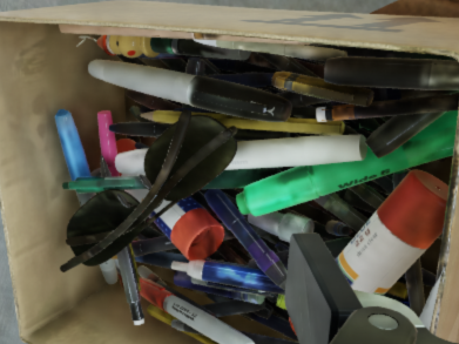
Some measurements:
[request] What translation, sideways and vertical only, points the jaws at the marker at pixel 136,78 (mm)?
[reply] left: 6 millimetres, up: 17 millimetres
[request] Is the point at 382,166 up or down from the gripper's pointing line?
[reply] down
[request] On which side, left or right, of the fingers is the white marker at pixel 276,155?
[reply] right
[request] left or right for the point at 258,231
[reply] right
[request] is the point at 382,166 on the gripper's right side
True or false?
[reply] true
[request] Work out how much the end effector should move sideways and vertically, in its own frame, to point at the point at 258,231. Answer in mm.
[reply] right: 66 millimetres, down: 74 millimetres
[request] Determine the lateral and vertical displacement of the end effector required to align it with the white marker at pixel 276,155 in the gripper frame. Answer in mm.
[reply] right: 62 millimetres, down: 10 millimetres
